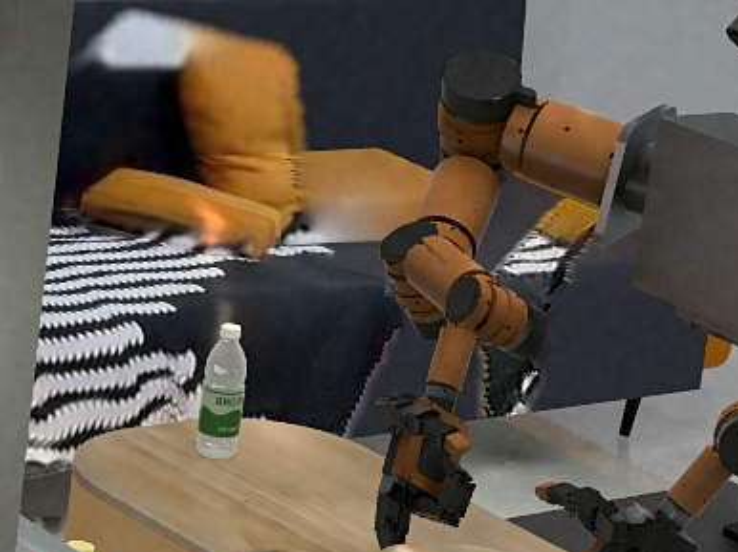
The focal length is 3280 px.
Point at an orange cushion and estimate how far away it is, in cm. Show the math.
Pixel: (226, 233)
Endpoints: (88, 188), (278, 239)
Apparent size = sqrt((278 - 88)^2 + (239 - 188)^2) = 197 px
True size ≈ 37.3 cm
Distance from the camera = focal length * true size / apparent size = 3280 * 37.3 / 197 = 621.0 cm
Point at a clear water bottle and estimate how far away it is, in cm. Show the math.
Pixel: (220, 363)
Endpoints: (214, 458), (229, 338)
Apparent size = sqrt((229 - 214)^2 + (458 - 338)^2) = 121 px
True size ≈ 18.5 cm
Distance from the camera = focal length * true size / apparent size = 3280 * 18.5 / 121 = 501.5 cm
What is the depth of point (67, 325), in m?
5.718
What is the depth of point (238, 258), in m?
6.185
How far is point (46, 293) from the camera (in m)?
5.814
